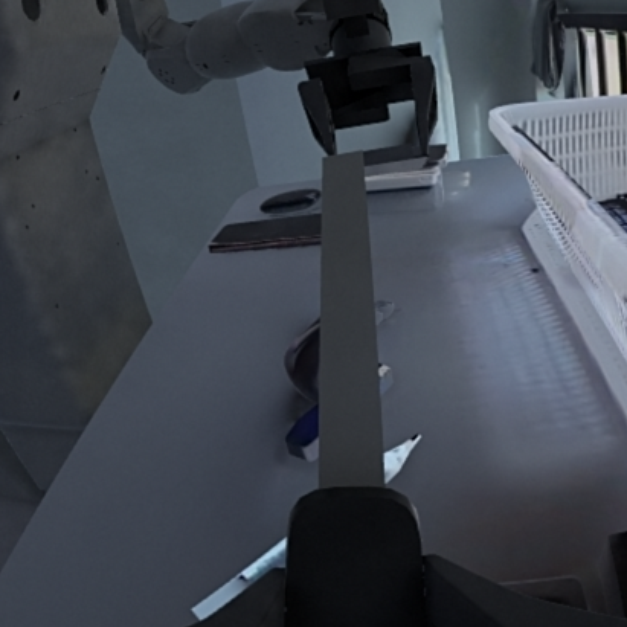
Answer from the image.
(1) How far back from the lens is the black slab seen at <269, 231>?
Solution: About 60.8 centimetres
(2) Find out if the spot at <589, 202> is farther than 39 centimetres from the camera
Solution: Nope
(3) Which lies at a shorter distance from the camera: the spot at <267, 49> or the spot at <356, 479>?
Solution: The spot at <356, 479>
